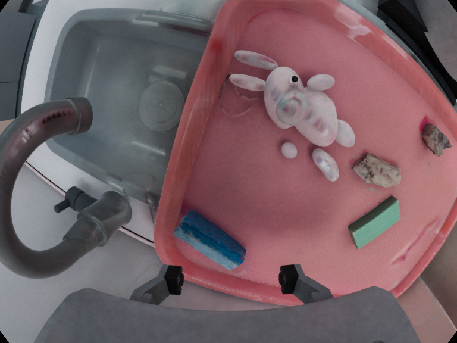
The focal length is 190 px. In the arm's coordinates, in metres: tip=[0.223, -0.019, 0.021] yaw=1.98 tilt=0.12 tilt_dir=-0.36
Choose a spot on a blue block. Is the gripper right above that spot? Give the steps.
Blue block: pixel (207, 243)
Going straight down, the gripper lands at: (234, 236)
Error right in the image ≈ -0.023 m
Error up in the image ≈ 0.005 m, after correcting for the viewing angle (in raw pixels, the point is below the landing spot)
Image right, in the arm's axes = (cos(yaw), sin(yaw)) = (cos(1.98), sin(1.98)) = (-0.398, 0.917)
Image up, in the arm's axes = (-sin(yaw), cos(yaw)) = (-0.917, -0.398)
Move = error right × image right + error up × image up = -0.023 × (-0.398, 0.917) + 0.005 × (-0.917, -0.398) = (0.005, -0.023) m
New position = tip + move = (0.223, -0.019) + (0.005, -0.023) = (0.228, -0.042) m
Distance to move = √(0.005² + (-0.023)²) = 0.024 m
Lined up (within 0.02 m)? 0.024 ≥ 0.02, so no
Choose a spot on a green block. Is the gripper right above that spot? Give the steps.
Green block: pixel (391, 206)
Going straight down, the gripper lands at: (234, 236)
Error right in the image ≈ 0.159 m
Error up in the image ≈ 0.038 m
Image right, in the arm's axes = (cos(yaw), sin(yaw)) = (cos(1.98), sin(1.98)) = (-0.398, 0.917)
Image up, in the arm's axes = (-sin(yaw), cos(yaw)) = (-0.917, -0.398)
Move = error right × image right + error up × image up = 0.159 × (-0.398, 0.917) + 0.038 × (-0.917, -0.398) = (-0.098, 0.131) m
New position = tip + move = (0.223, -0.019) + (-0.098, 0.131) = (0.125, 0.112) m
Distance to move = √((-0.098)² + 0.131²) = 0.164 m
Lined up (within 0.02 m)? 0.164 ≥ 0.02, so no
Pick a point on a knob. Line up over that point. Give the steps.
Knob: pixel (72, 195)
Going straight down, the gripper lands at: (234, 236)
Error right in the image ≈ -0.172 m
Error up in the image ≈ 0.042 m
Image right, in the arm's axes = (cos(yaw), sin(yaw)) = (cos(1.98), sin(1.98)) = (-0.398, 0.917)
Image up, in the arm's axes = (-sin(yaw), cos(yaw)) = (-0.917, -0.398)
Move = error right × image right + error up × image up = -0.172 × (-0.398, 0.917) + 0.042 × (-0.917, -0.398) = (0.030, -0.174) m
New position = tip + move = (0.223, -0.019) + (0.030, -0.174) = (0.253, -0.193) m
Distance to move = √(0.030² + (-0.174)²) = 0.177 m
Already lined up (within 0.02 m)? 0.177 ≥ 0.02, so no
